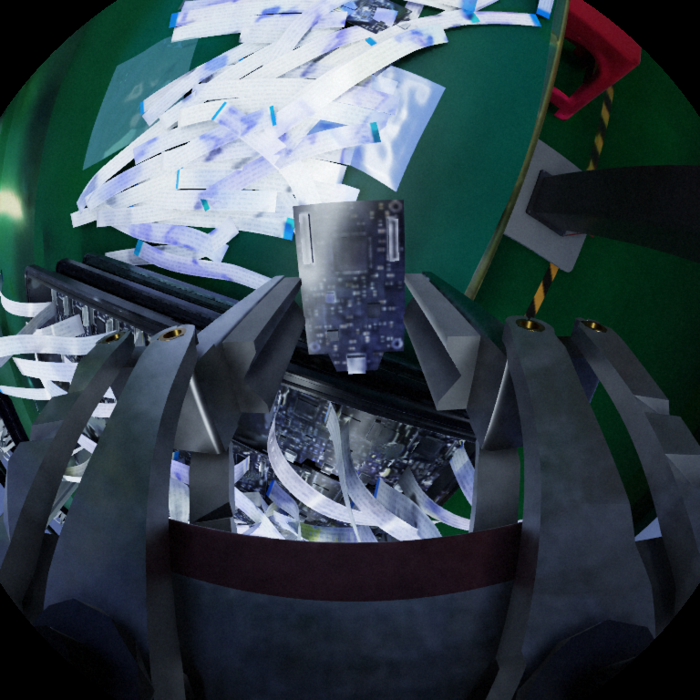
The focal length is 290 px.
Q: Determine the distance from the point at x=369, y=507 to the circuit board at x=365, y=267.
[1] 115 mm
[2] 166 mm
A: [1] 115 mm
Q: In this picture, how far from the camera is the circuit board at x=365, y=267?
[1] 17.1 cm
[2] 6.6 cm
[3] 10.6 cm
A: [3] 10.6 cm
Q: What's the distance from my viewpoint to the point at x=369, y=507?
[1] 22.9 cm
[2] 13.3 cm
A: [2] 13.3 cm
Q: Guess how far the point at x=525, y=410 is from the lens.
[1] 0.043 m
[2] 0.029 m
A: [2] 0.029 m
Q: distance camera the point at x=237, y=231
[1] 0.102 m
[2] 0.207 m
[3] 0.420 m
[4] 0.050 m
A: [2] 0.207 m
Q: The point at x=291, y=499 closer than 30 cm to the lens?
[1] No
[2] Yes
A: [2] Yes
